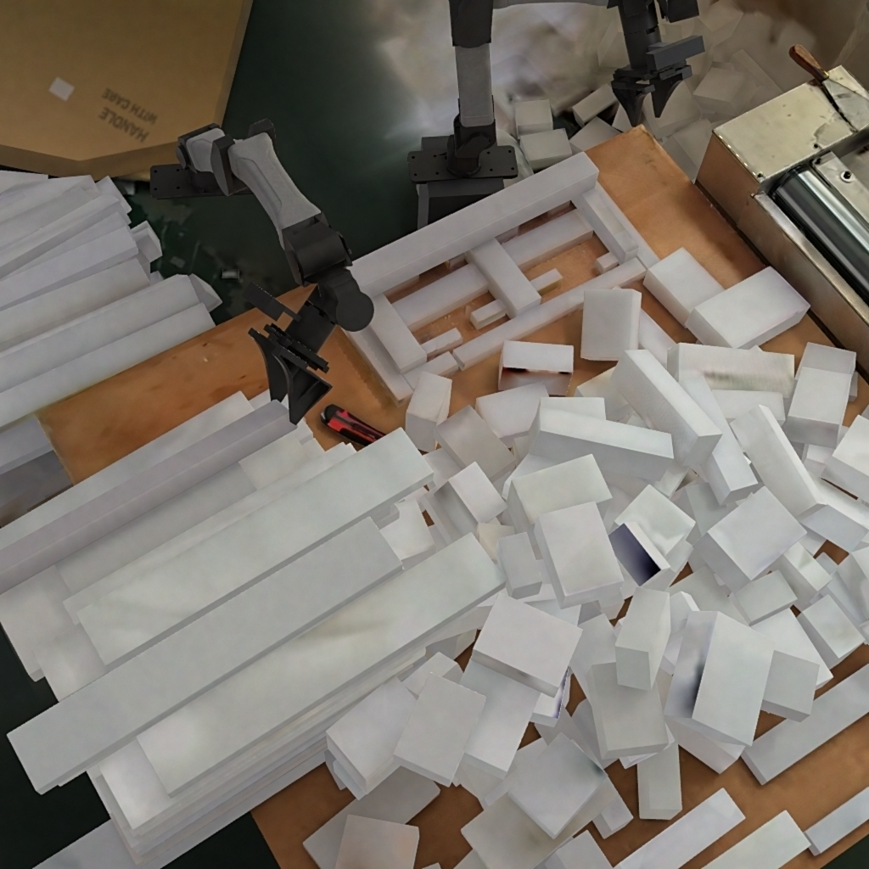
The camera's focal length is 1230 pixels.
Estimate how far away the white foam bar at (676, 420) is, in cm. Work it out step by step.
Real size ~ 20.4 cm
Edge pixels: (620, 357), (708, 457)
Apparent size = sqrt((708 - 620)**2 + (457 - 357)**2) = 133 px
Distance from the camera = focal length * real size / apparent size = 1230 * 20.4 / 133 = 188.7 cm
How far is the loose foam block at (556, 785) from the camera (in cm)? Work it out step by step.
Real size ~ 10.9 cm
Edge pixels: (529, 816), (585, 754)
Apparent size = sqrt((585 - 529)**2 + (816 - 754)**2) = 84 px
Distance from the camera = focal length * real size / apparent size = 1230 * 10.9 / 84 = 159.6 cm
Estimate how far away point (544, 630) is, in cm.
152.8
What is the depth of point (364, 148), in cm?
309.5
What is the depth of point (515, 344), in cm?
200.6
